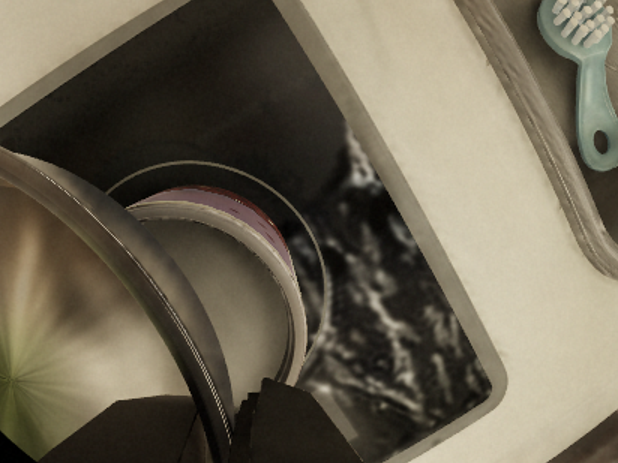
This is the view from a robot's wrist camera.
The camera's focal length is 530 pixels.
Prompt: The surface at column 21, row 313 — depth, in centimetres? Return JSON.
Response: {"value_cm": 8.9}

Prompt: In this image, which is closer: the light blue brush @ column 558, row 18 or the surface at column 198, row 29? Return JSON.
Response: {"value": "surface at column 198, row 29"}

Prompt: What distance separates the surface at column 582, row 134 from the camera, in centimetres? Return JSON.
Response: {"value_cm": 25.2}

